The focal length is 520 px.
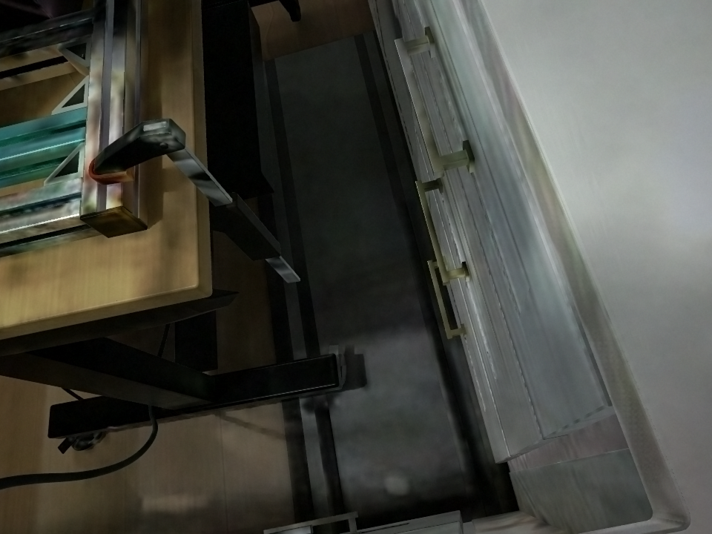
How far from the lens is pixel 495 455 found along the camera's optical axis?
0.851 metres

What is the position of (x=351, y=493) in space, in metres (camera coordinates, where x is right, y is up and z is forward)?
(-0.008, -0.444, 1.012)

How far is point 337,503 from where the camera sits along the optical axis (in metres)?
1.010

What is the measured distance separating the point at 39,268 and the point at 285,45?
1.242m

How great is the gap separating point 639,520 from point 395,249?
0.948 m

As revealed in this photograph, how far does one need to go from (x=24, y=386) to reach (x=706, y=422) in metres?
1.431

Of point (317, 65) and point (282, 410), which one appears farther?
point (317, 65)

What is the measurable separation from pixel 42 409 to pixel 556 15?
1.355 metres

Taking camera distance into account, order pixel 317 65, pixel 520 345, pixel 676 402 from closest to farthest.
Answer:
pixel 676 402
pixel 520 345
pixel 317 65

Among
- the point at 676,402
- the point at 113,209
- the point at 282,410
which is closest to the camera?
the point at 676,402

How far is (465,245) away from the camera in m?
0.575

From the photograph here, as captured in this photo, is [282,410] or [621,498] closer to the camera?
[621,498]

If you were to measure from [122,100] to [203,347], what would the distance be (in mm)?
667

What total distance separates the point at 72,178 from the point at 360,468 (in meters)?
0.792

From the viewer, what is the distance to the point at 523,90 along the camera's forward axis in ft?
0.696

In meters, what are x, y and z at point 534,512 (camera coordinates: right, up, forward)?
(0.233, -0.321, 0.672)

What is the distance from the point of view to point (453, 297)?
0.920m

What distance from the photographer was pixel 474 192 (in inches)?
16.29

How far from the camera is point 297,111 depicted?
140.5cm

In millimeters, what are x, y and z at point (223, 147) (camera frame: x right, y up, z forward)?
(-282, 255, 1105)

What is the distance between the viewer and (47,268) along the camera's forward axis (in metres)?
0.458

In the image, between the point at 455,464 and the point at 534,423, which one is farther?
the point at 455,464

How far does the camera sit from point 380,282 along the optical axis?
1170 millimetres
